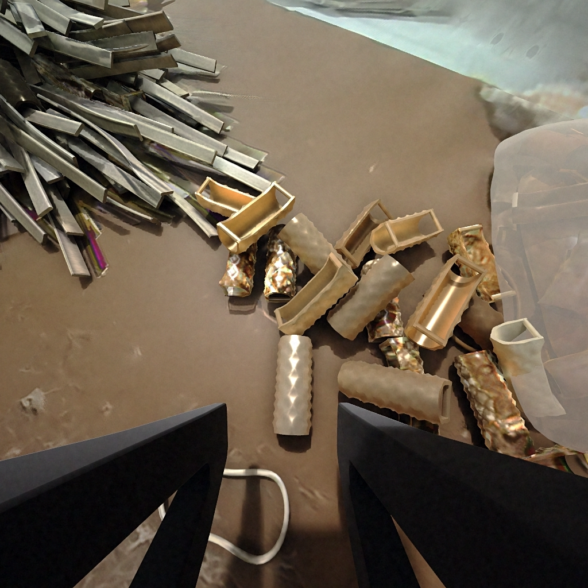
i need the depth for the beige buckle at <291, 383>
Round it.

Maybe 10 centimetres.

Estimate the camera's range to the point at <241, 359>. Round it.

I'd estimate 11 centimetres.

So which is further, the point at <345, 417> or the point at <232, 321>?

It's the point at <232, 321>.

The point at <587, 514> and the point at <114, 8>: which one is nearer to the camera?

The point at <587, 514> is nearer the lens.

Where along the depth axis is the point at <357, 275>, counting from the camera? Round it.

Approximately 13 centimetres.

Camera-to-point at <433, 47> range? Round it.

It's about 21 centimetres away.

